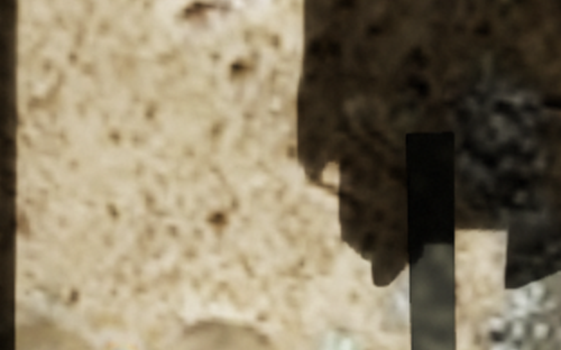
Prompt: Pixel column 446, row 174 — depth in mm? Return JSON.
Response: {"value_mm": 95}

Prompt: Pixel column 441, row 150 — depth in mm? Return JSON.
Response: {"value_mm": 95}

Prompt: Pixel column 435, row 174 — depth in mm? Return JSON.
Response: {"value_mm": 96}

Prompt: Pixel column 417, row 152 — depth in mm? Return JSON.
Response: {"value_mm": 96}

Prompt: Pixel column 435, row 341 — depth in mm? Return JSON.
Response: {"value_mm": 102}

